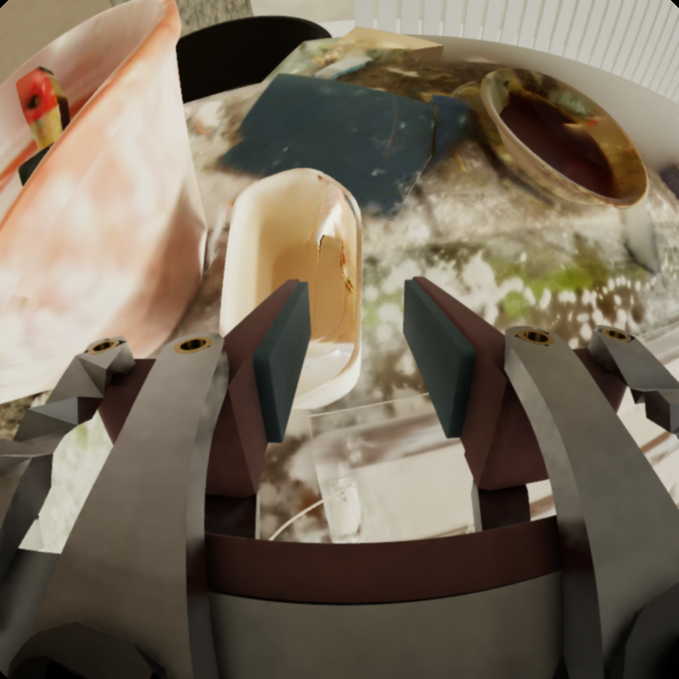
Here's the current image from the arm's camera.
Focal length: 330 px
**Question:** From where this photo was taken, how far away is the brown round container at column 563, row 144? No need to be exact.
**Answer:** 9 inches

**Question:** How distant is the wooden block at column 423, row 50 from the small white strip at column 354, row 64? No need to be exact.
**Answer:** 3 inches

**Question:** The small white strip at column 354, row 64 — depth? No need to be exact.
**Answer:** 10 inches

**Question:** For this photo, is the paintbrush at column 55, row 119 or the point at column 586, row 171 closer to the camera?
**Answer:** the paintbrush at column 55, row 119

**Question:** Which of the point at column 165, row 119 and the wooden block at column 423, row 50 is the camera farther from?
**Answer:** the wooden block at column 423, row 50

